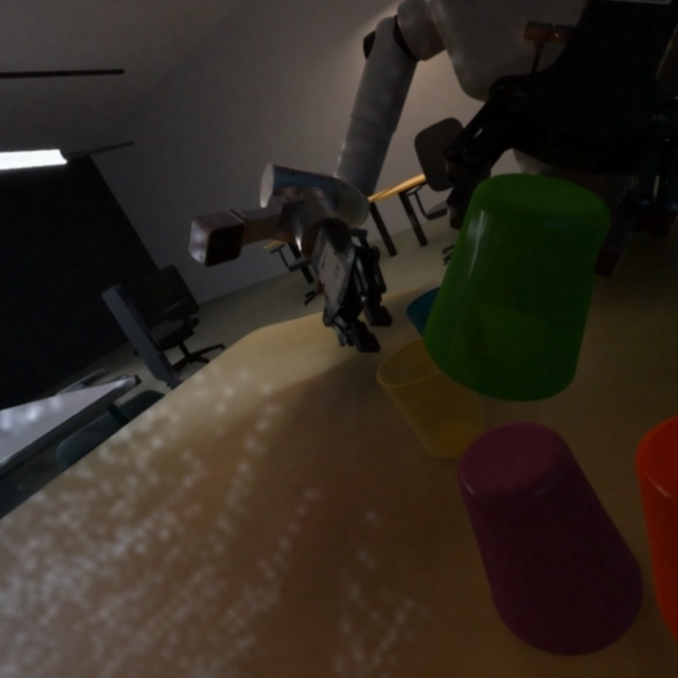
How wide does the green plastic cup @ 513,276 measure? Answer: 6.3 cm
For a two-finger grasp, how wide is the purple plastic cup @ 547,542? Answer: 6.8 cm
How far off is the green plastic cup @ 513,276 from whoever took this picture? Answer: 18.0 cm
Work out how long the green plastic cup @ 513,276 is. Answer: 10.3 cm
